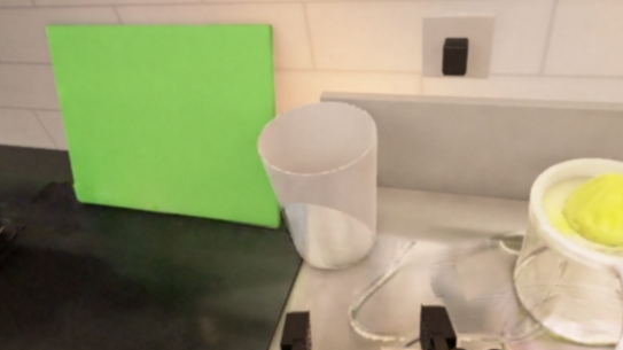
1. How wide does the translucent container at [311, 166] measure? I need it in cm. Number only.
13.3
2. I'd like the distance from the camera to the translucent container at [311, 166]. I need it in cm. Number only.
67.6
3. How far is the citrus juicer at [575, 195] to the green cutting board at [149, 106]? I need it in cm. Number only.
60.2
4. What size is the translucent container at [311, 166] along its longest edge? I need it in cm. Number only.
22.5
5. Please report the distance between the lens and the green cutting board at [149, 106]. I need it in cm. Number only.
71.3
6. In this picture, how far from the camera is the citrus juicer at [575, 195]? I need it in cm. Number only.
48.6
